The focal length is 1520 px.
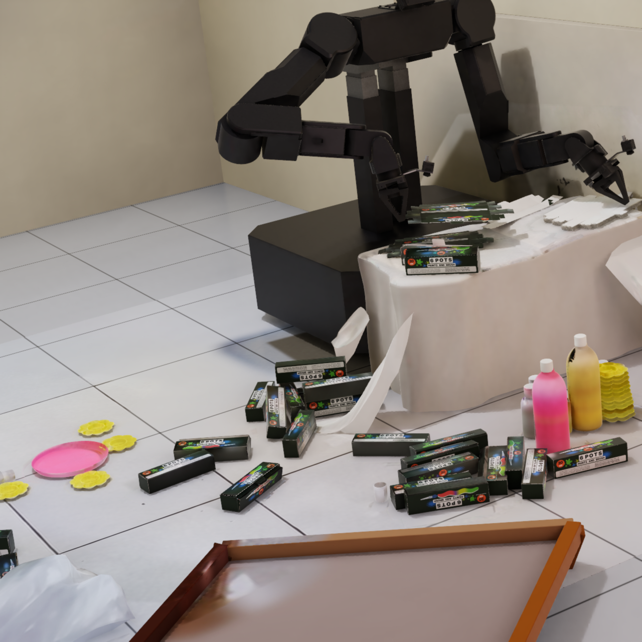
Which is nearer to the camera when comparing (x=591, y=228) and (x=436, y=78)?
(x=591, y=228)

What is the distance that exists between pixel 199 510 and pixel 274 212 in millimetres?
2239

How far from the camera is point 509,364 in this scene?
341.2cm

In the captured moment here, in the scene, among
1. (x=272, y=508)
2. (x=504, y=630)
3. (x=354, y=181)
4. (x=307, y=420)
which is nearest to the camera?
(x=504, y=630)

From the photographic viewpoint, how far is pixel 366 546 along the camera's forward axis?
2659mm

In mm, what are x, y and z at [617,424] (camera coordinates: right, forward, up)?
(626, 3198, -217)

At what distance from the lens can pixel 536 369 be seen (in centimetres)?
344.5

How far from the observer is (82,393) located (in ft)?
12.24

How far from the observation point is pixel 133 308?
14.176 feet

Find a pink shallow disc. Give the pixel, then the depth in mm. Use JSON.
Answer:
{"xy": [77, 454], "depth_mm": 3367}

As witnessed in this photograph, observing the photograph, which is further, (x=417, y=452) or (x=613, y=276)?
(x=613, y=276)

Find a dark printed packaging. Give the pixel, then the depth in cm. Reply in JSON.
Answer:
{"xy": [419, 214], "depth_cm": 348.0}

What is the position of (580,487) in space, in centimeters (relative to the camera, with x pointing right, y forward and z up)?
(50.2, 293.9, -32.3)

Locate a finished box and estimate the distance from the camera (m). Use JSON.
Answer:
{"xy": [430, 259], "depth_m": 3.300}

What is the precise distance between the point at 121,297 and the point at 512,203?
1319 millimetres

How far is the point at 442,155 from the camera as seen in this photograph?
4.30 metres

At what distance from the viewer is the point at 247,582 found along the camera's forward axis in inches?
102.74

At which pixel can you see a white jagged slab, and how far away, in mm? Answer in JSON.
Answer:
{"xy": [597, 211], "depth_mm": 3528}

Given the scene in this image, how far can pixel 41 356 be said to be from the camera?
4.03 meters

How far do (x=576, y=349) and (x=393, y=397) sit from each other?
507mm

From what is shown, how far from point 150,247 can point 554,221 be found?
178.8 cm
